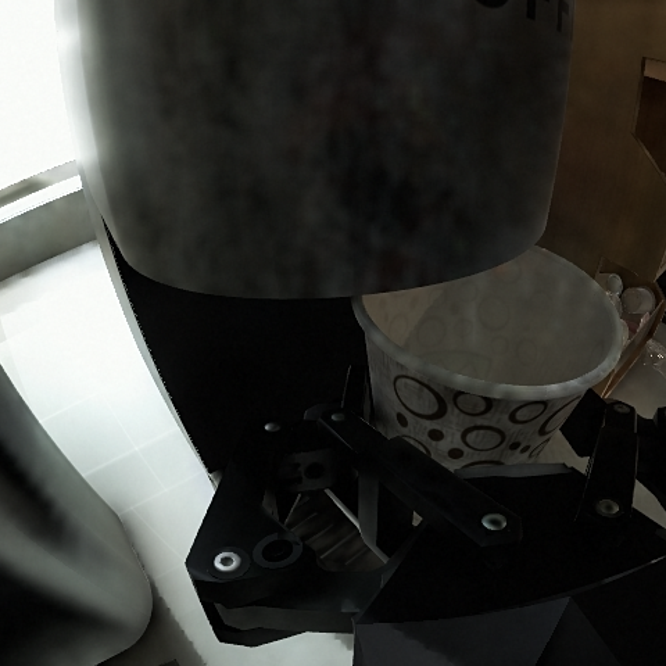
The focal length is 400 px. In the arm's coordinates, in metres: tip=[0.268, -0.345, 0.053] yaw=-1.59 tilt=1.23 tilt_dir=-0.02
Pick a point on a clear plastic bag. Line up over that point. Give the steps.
Clear plastic bag: pixel (663, 362)
Going straight down, the gripper lands at: (442, 446)
Gap right in the picture ≈ 0.244 m
Gap up in the picture ≈ 0.108 m
Picture right, in the arm's axes = (cos(yaw), sin(yaw)) = (cos(-1.59), sin(-1.59)) = (-0.019, -1.000)
Picture up, in the arm's axes = (-sin(yaw), cos(yaw)) = (1.000, -0.019)
Move = gap right * picture right + gap up * picture up = 0.244 * (-0.019, -1.000) + 0.108 * (1.000, -0.019) = (0.103, -0.246) m
New position = tip + move = (0.268, -0.345) + (0.103, -0.246) = (0.371, -0.591) m
Length of the move = sqrt(0.103^2 + (-0.246)^2) = 0.267 m
Lined up already (within 0.02 m)? 0.267 >= 0.02, so no
